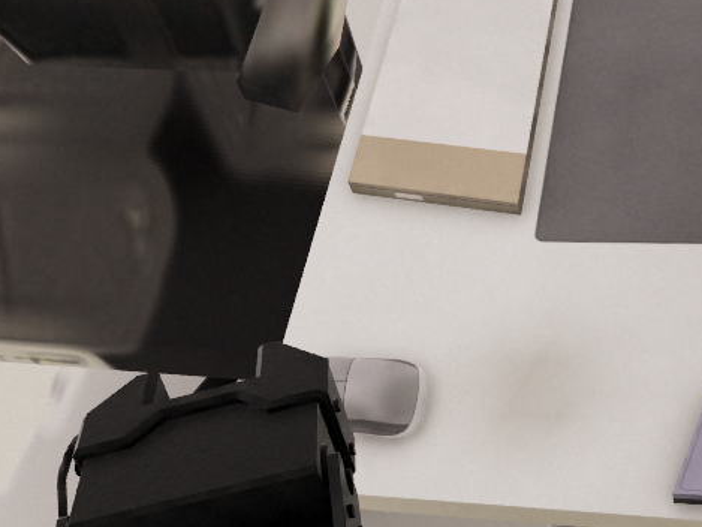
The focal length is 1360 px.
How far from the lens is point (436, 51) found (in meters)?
1.20

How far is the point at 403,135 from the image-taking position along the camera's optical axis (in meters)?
1.15

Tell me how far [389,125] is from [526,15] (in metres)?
0.16

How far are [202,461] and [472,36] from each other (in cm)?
79.0

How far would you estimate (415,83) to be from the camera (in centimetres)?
118.1

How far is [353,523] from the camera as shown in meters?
0.46

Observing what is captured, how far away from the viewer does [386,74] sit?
1197 millimetres

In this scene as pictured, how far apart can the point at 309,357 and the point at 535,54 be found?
716 millimetres

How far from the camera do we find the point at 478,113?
1141 mm

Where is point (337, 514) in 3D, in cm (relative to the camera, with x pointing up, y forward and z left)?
(-8.2, 44.2, 0.4)

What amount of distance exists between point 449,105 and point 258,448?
72.4 cm

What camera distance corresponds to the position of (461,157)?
1117 mm

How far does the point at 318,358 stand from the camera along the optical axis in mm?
500

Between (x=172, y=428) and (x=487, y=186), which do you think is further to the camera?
(x=487, y=186)

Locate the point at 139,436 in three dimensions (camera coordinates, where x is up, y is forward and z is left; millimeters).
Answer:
(-63, 493, 76)

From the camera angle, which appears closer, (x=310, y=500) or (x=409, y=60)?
(x=310, y=500)

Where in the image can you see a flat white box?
(475, 42)

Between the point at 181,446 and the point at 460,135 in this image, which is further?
the point at 460,135
